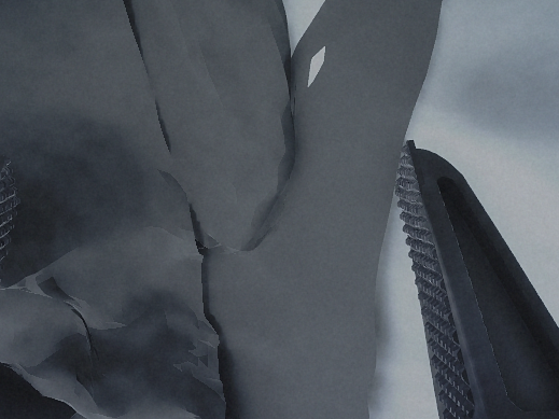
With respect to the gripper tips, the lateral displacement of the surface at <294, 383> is 2 centimetres right.
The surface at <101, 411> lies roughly 10 centimetres from the fingertips.
